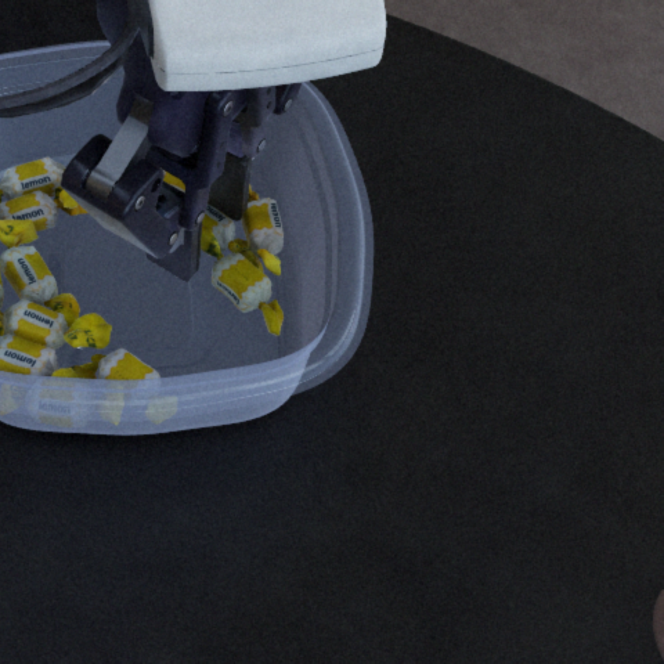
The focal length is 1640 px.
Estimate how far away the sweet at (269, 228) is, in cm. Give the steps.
Actual size ≈ 1.5 cm
Opposite edges: (245, 235), (282, 225)
Apparent size = √((282 − 245)² + (235 − 225)²) = 38 px
Depth = focal length × actual size / apparent size = 1640 × 1.5 / 38 = 64.7 cm
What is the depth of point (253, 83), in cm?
44.7
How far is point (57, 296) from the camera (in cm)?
63.7
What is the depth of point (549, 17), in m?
1.766
